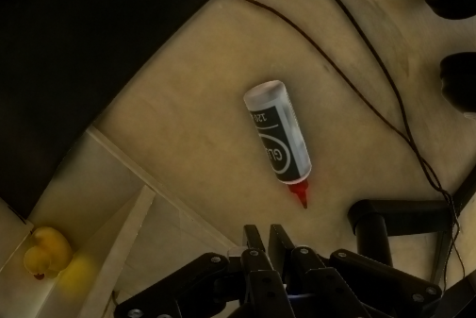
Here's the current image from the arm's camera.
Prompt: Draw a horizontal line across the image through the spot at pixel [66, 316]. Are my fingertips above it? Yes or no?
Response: Yes.

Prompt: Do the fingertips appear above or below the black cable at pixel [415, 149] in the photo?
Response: In the photo, the fingertips are below the black cable at pixel [415, 149].

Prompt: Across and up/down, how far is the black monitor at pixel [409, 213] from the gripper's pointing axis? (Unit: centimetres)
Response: To center the black monitor at pixel [409, 213] on the tool axis, the gripper moves 23 cm right and 3 cm down.

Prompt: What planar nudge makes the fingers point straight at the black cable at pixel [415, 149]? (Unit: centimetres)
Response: 21 cm right and 5 cm up in the gripper frame.

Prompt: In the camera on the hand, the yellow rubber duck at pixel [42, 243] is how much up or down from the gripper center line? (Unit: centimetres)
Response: Approximately 11 cm down.

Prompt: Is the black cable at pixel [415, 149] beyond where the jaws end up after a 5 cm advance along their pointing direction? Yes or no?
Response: Yes.

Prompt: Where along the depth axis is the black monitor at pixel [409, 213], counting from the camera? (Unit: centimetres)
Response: Maybe 28 cm.

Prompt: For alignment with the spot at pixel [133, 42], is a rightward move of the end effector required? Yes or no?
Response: No.

